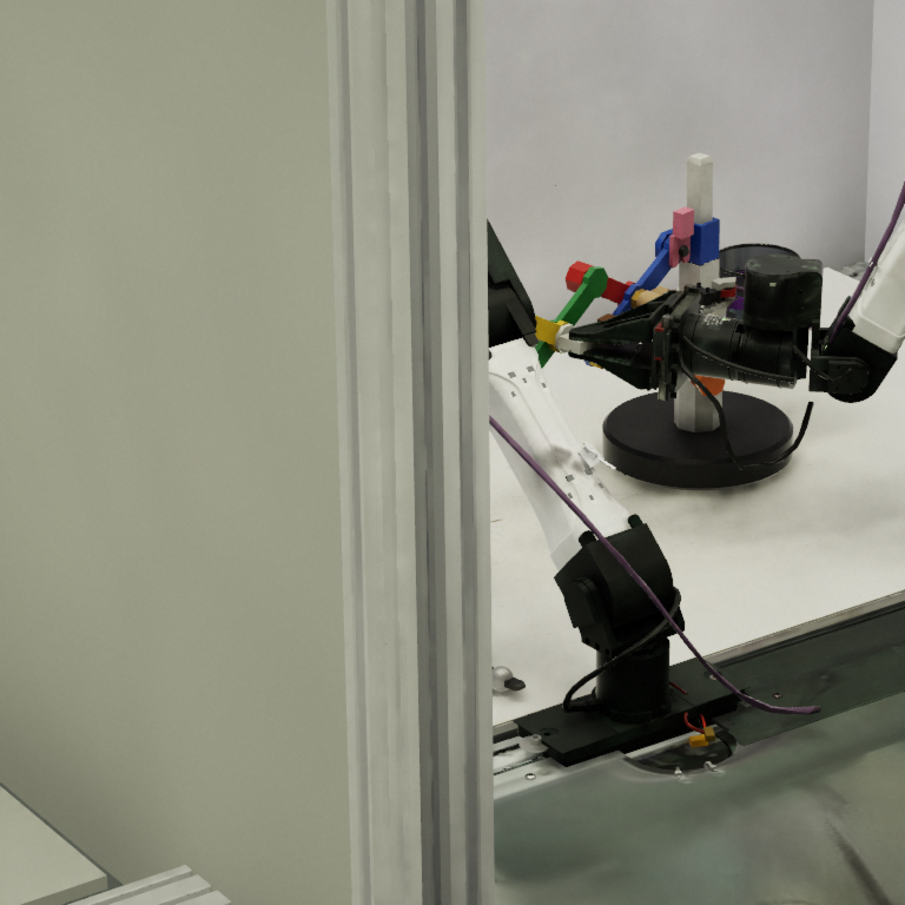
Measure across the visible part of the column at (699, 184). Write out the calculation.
Physical span ≈ 7.0 cm
Opposite edges: (699, 153), (699, 225)
Span in the image = 225 − 153 = 72 px
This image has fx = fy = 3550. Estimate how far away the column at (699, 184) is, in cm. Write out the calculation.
Depth = focal length × physical span / span in the image = 3550 × 7.0 / 72 = 345.1 cm
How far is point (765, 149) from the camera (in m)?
3.968
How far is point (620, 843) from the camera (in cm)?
283.2
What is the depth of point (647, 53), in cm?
383.1
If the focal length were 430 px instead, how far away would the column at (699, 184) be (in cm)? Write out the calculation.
Depth = focal length × physical span / span in the image = 430 × 7.0 / 72 = 41.8 cm
